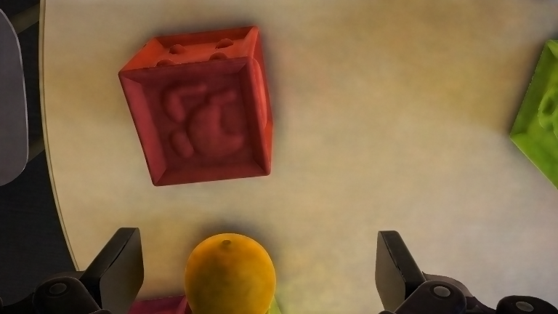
Prompt: Estimate how much forward motion is left before the fingertips draw even with the red block seen at [218, 130]. In m, please. Number only.
Response: 0.031

Prompt: Left or right of the claw is the red block seen at [218, 130]?
Response: left

Prompt: left or right to line up w/ the spot at [350, 271]?
Response: right

Prompt: Approach-axis distance from fingertips to the spot at [487, 232], please. In m, please. Number only.
Response: 0.102

